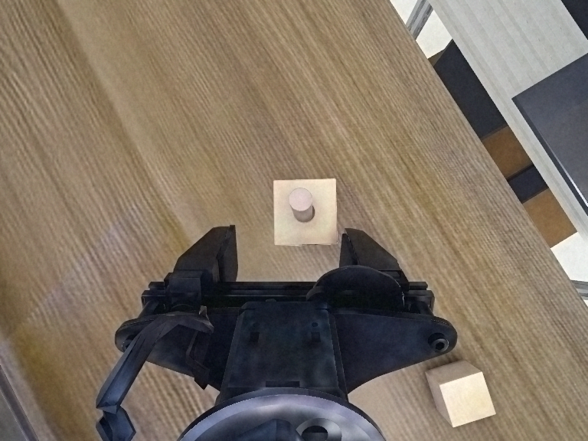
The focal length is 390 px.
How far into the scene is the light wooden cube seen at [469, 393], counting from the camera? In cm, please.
25.9 cm

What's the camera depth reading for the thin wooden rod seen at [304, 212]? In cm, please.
14.9 cm

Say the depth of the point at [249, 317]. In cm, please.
10.8 cm

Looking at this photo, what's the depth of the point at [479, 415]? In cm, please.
25.8 cm

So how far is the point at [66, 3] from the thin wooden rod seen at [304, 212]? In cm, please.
30.1 cm

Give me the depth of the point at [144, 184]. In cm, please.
30.0 cm

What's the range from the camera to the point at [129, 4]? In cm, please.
31.0 cm

